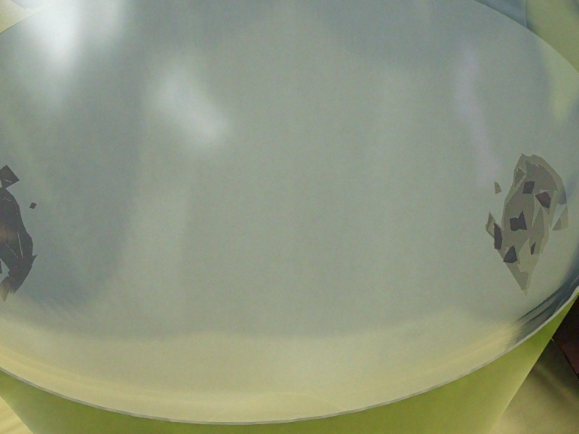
The range from the camera to the spot at <554, 432> is 25.1 cm.
Seen from the camera, the spot at <178, 421> lies at a depth of 3.0 cm.
The range from the camera to the spot at <393, 410> is 3.1 cm.
From the camera's viewpoint, the closer of the spot at <516, 418> and the spot at <454, 395> is the spot at <454, 395>.
